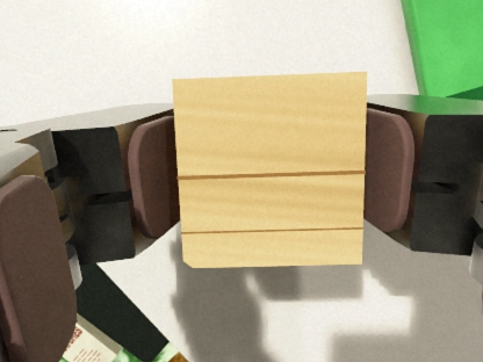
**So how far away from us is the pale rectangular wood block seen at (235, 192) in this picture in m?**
0.114

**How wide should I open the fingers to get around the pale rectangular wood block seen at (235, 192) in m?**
0.047

